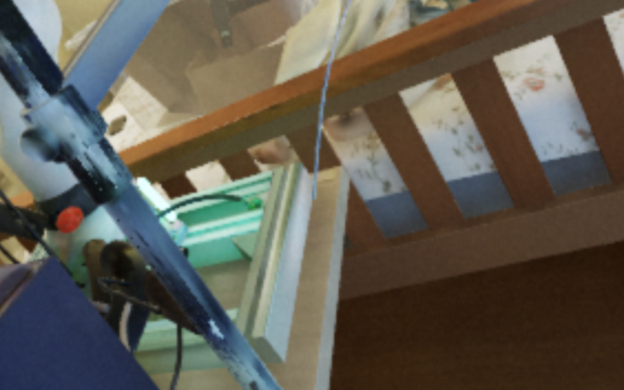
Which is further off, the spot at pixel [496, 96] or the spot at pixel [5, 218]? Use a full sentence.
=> Of the spot at pixel [496, 96] and the spot at pixel [5, 218], the more remote from the camera is the spot at pixel [496, 96].
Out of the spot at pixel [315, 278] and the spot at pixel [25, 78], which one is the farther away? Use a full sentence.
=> Between the spot at pixel [315, 278] and the spot at pixel [25, 78], the one lying at greater depth is the spot at pixel [315, 278].
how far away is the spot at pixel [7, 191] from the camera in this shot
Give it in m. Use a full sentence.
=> The z-distance from the camera to the spot at pixel [7, 191] is 2.535 m.
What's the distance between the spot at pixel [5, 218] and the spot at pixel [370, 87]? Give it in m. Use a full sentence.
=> As the crow flies, the spot at pixel [5, 218] to the spot at pixel [370, 87] is 0.480 m.
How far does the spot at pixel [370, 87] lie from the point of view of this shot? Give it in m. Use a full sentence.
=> Measured from the camera, the spot at pixel [370, 87] is 0.792 m away.
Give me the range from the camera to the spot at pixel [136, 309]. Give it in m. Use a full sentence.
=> The scene depth at the spot at pixel [136, 309] is 0.552 m.
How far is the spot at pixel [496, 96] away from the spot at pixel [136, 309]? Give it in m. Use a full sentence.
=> distance from the spot at pixel [496, 96] to the spot at pixel [136, 309] is roughly 0.518 m
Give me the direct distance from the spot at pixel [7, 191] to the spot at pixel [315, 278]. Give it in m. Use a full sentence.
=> The spot at pixel [7, 191] and the spot at pixel [315, 278] are 2.347 m apart.
